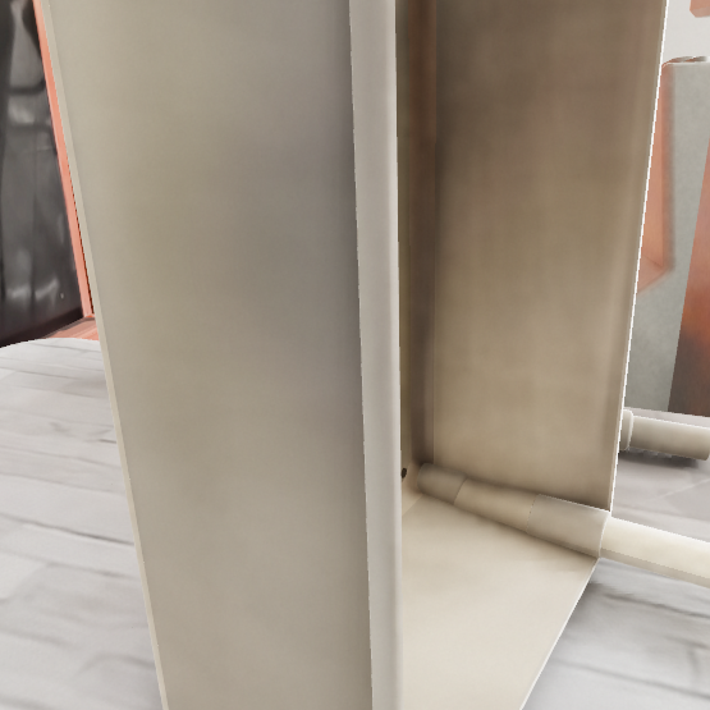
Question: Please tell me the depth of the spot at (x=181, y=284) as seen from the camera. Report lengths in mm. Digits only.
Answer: 134

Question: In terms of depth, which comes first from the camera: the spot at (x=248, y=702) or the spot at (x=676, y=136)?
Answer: spot at (x=248, y=702)

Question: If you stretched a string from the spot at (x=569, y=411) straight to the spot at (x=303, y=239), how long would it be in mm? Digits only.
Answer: 188

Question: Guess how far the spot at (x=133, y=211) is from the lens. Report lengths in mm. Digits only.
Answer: 136

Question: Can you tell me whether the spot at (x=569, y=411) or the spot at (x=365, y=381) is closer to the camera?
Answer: spot at (x=365, y=381)

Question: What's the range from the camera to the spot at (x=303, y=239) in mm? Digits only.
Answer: 115

